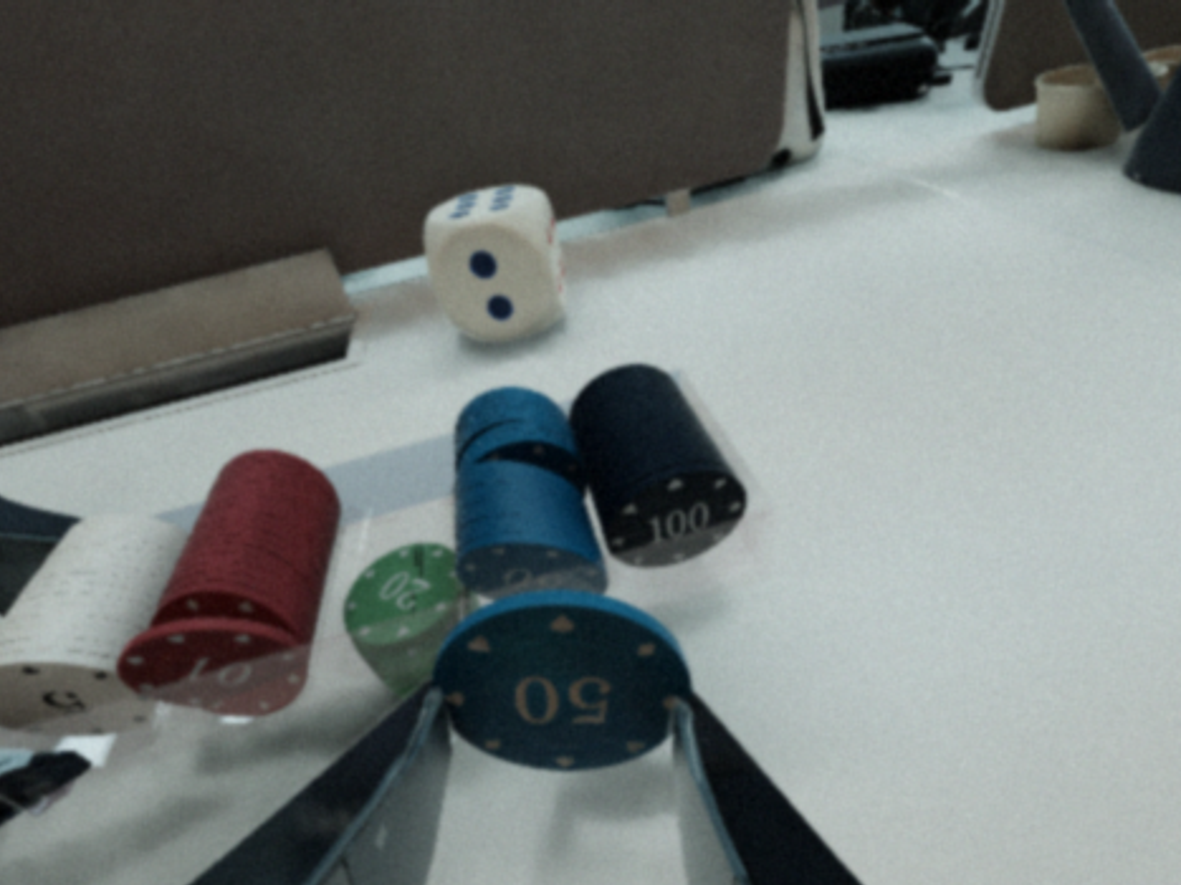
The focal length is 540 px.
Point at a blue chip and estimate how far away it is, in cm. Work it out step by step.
Pixel: (618, 706)
Edge pixels: (433, 680), (690, 680)
Apparent size = 690 - 433 = 257 px
Actual size ≈ 3.7 cm
Distance from the camera = focal length * actual size / apparent size = 540 * 3.7 / 257 = 7.8 cm
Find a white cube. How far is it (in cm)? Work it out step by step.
Pixel: (504, 246)
Edge pixels: (480, 189), (510, 341)
Apparent size = sqrt((510 - 480)^2 + (341 - 189)^2) = 155 px
Actual size ≈ 10.6 cm
Distance from the camera = focal length * actual size / apparent size = 540 * 10.6 / 155 = 36.9 cm
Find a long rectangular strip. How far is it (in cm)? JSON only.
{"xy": [94, 329], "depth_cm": 44.2}
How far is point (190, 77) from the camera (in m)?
0.384
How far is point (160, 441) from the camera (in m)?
0.370
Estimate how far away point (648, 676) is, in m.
0.077
